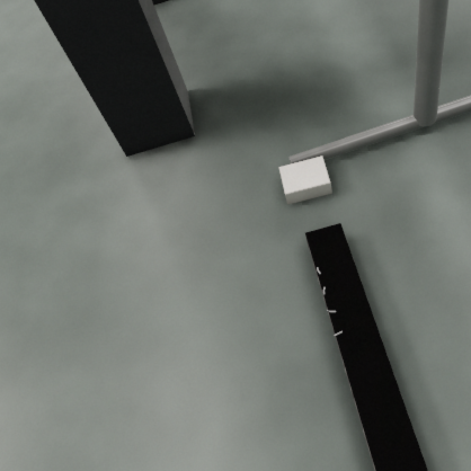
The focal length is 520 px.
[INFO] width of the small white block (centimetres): 7.4
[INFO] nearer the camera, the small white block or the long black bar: long black bar
